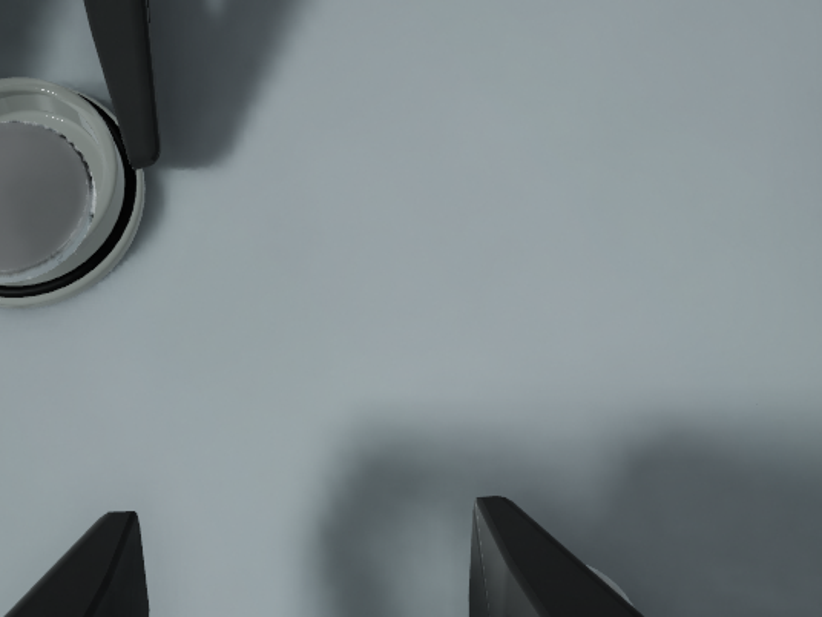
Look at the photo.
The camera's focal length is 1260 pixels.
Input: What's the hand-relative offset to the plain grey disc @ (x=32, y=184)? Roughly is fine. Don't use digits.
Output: One inch to the left; one inch up; two inches forward.
